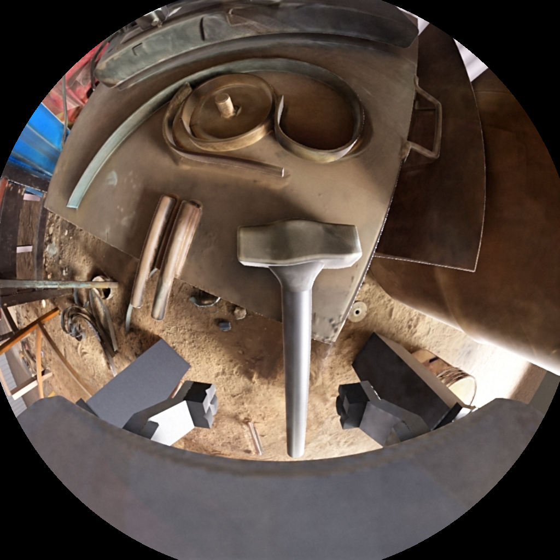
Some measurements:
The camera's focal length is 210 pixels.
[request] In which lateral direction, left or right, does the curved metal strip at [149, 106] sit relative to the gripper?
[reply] Left, judging by the image.
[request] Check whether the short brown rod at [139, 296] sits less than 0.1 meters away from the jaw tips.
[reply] no
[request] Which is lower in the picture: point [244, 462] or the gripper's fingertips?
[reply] Point [244, 462] is lower in the picture.
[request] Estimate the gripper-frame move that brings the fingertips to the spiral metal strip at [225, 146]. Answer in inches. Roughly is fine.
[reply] It's 2 inches to the left, 7 inches up and 4 inches forward.
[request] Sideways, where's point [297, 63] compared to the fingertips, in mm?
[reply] About 21 millimeters to the right.
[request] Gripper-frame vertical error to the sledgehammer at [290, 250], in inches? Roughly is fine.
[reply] The gripper should go 3 inches up.
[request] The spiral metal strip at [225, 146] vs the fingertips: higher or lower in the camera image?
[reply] The spiral metal strip at [225, 146] is higher in the camera image.
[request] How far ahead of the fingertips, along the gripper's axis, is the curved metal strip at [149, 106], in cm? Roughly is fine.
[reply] 10 centimeters more.
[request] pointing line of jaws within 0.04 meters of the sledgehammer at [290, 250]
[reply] no
